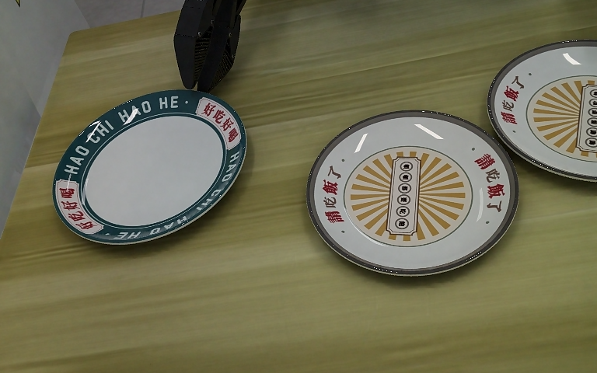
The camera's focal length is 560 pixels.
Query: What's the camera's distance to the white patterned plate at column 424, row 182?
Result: Close to 49.5 cm.
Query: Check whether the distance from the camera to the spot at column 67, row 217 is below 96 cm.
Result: yes
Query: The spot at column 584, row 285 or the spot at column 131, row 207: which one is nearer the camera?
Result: That's the spot at column 584, row 285.
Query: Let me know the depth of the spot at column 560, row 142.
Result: I'd say 49.5 cm.
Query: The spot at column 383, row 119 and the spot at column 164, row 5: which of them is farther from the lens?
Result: The spot at column 164, row 5, I'd say.
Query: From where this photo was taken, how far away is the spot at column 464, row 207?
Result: Roughly 47.1 cm from the viewpoint.
